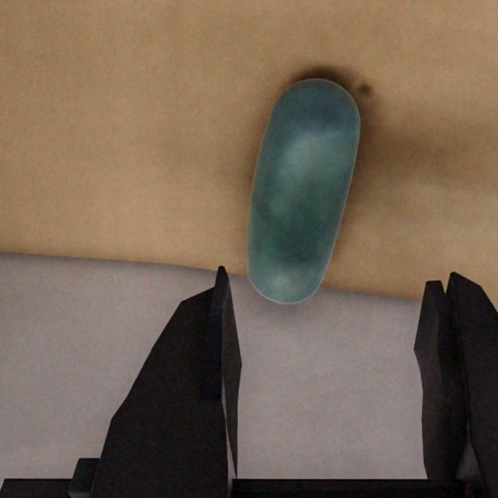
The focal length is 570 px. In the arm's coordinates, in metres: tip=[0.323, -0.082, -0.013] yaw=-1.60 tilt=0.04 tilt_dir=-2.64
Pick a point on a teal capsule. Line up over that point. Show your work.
Teal capsule: at (296, 216)
Where the gripper would land: (322, 217)
Offset right in the picture ≈ -0.006 m
Offset up in the picture ≈ 0.002 m
Picture right, in the arm's axes = (cos(yaw), sin(yaw)) = (cos(-1.60), sin(-1.60)) = (-0.029, -1.000)
Picture up, in the arm's axes = (-sin(yaw), cos(yaw)) = (1.000, -0.029)
Move = offset right × picture right + offset up × picture up = -0.006 × (-0.029, -1.000) + 0.002 × (1.000, -0.029) = (0.002, 0.006) m
Goal = tip + move = (0.323, -0.082) + (0.002, 0.006) = (0.325, -0.076) m
Length of the move = √(0.002² + 0.006²) = 0.006 m
Already lined up (within 0.02 m)? 0.006 < 0.02, so yes
